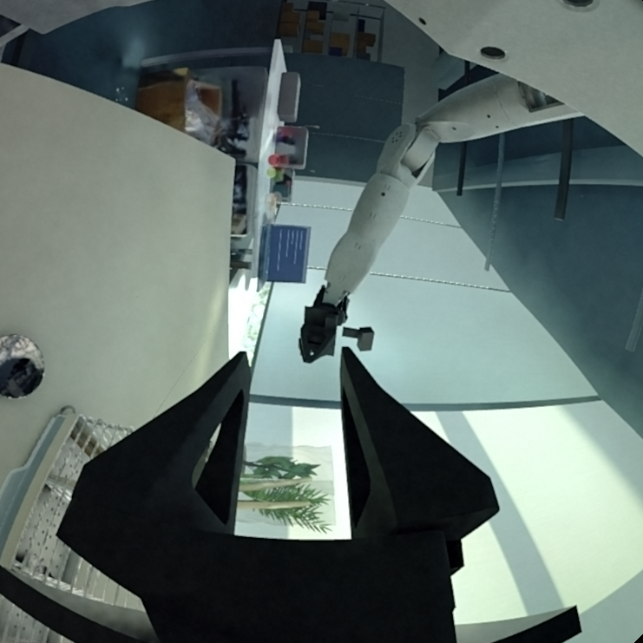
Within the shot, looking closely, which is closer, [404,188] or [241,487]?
[241,487]

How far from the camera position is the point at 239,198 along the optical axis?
4.771ft

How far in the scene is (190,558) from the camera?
37 mm

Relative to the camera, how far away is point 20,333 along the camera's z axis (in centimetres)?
15.0

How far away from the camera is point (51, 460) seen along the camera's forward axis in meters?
0.15

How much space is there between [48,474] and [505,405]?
1.85 m

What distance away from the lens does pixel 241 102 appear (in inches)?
48.48

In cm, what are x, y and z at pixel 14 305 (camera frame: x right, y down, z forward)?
(-21.2, -1.0, 14.2)

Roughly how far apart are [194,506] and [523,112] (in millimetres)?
643

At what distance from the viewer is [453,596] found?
3.2 cm

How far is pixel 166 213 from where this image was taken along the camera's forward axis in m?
0.38

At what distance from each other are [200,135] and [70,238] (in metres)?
1.43

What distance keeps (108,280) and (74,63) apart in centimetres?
123.5

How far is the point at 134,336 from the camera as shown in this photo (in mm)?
332

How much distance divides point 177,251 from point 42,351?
0.30 metres

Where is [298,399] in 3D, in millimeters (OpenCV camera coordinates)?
(-106, 367, 1441)

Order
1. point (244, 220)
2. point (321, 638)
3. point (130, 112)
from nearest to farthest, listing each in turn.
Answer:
point (321, 638)
point (130, 112)
point (244, 220)

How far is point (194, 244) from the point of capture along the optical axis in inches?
20.27

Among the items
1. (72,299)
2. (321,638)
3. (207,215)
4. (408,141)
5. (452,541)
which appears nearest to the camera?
(321,638)

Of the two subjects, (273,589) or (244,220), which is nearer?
(273,589)

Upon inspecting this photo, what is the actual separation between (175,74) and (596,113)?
1.71 metres

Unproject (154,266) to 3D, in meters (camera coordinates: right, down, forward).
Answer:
(-0.221, -0.072, 0.370)

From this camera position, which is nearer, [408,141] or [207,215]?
[207,215]
